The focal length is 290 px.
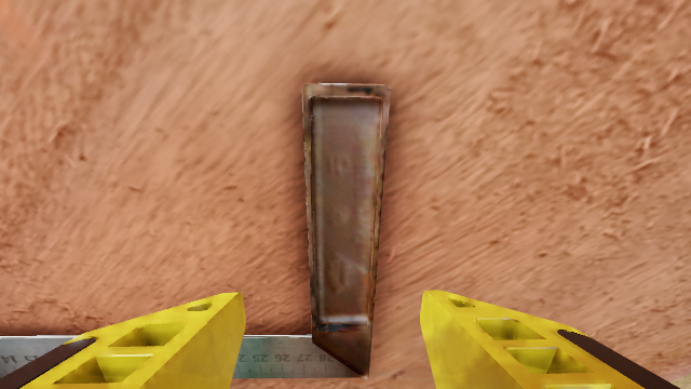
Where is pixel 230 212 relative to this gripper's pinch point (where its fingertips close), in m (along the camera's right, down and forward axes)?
(-0.039, -0.029, 0.013)

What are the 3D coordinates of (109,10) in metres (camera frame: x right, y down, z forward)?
(-0.065, -0.051, 0.079)

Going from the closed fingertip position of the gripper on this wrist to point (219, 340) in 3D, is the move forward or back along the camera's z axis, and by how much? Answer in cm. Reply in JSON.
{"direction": "back", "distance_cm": 1.8}

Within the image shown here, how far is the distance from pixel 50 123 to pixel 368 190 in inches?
4.10

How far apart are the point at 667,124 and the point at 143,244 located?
0.193 metres

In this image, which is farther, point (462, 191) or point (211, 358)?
point (462, 191)

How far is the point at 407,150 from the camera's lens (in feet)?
0.323

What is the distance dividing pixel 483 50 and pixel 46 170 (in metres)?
0.148

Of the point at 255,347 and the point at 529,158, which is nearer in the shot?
the point at 529,158

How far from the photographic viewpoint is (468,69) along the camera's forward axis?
0.089m

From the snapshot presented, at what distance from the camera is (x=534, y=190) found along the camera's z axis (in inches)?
4.17

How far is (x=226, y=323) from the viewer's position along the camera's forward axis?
0.257 feet

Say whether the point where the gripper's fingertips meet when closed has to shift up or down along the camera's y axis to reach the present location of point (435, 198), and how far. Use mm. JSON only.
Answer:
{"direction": "up", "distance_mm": 35}

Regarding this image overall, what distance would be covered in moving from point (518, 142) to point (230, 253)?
0.114 m

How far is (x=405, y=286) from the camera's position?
0.123m

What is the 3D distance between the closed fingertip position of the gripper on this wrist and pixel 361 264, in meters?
0.021

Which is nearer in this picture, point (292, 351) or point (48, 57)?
point (48, 57)

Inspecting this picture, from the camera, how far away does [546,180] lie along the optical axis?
0.105 meters

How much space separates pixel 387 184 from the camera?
0.103 m

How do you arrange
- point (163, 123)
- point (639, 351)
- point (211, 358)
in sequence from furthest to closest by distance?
point (639, 351) → point (163, 123) → point (211, 358)

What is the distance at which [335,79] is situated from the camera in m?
0.089

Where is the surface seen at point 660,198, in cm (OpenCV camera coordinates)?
(11.9, 0.1, 10.8)

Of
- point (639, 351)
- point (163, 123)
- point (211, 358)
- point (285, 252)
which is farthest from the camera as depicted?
point (639, 351)

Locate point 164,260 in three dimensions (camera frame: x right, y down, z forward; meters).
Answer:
(-0.072, 0.026, 0.114)

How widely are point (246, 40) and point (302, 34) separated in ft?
0.054

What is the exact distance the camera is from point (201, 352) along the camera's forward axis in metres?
0.065

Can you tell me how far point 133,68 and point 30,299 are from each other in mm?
112
